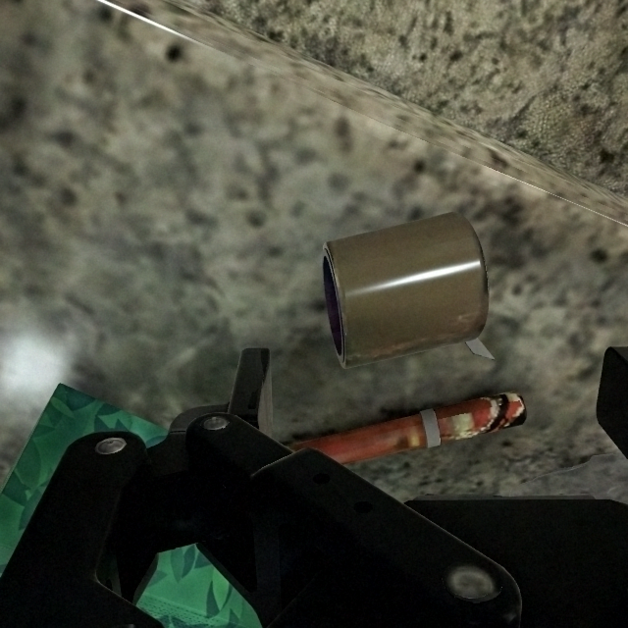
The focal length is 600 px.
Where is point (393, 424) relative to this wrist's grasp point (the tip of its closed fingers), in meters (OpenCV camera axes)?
(0.010, 0.044, 0.146)

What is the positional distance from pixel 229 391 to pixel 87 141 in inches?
5.52

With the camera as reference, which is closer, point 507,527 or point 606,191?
point 507,527

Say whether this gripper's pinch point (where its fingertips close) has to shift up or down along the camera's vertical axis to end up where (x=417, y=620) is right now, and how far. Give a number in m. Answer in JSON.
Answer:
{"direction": "down", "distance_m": 0.022}

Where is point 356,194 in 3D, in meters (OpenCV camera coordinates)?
(0.018, -0.051, 0.256)

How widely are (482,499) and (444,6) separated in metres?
0.299

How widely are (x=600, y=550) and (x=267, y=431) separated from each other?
77 mm

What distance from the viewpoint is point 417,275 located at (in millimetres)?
212

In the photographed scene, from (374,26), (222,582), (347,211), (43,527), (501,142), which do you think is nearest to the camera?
(43,527)

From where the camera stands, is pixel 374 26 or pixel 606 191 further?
pixel 606 191

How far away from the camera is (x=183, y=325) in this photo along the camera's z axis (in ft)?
0.960

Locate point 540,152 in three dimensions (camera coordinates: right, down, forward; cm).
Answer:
(13.7, -9.8, 36.5)

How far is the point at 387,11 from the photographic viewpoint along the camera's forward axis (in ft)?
1.054

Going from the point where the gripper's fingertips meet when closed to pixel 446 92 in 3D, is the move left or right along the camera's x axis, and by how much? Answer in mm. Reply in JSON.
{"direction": "right", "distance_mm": 44}

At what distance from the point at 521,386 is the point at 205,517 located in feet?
0.792

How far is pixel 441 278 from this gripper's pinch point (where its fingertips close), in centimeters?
4.9

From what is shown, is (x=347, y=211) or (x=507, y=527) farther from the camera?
(x=347, y=211)

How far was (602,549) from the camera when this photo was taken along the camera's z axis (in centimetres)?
8.5

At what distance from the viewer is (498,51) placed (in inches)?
13.11

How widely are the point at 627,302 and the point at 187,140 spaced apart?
215mm

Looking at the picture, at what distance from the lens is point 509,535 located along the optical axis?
88 millimetres

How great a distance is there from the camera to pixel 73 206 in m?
0.258

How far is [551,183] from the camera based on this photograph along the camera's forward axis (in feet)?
0.851

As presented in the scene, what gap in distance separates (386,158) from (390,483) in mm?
198

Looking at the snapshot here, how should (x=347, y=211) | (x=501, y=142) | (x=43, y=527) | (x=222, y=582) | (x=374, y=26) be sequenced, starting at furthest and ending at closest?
1. (x=501, y=142)
2. (x=374, y=26)
3. (x=222, y=582)
4. (x=347, y=211)
5. (x=43, y=527)

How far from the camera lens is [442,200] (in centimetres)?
25.8

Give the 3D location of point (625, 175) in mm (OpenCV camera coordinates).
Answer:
(193, -86, 374)
